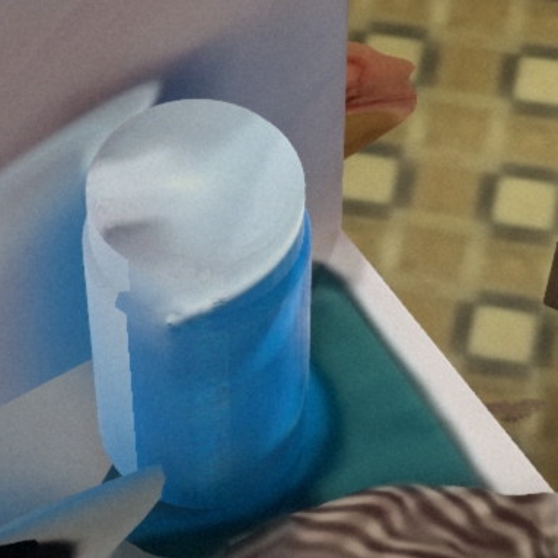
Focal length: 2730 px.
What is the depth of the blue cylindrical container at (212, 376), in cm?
112.3
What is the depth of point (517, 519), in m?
1.134
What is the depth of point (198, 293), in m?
1.028
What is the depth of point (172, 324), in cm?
104.2
